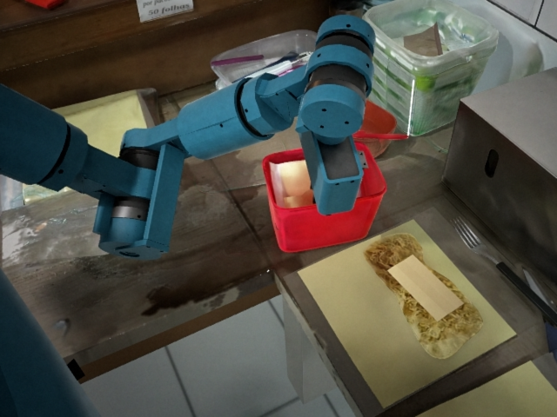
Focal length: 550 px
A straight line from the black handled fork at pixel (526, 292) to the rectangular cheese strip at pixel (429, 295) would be 135 mm long.
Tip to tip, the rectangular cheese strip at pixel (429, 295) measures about 100 mm.
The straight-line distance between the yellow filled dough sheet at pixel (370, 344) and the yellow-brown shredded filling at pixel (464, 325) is 127 mm.
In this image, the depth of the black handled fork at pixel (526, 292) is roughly 759 mm.
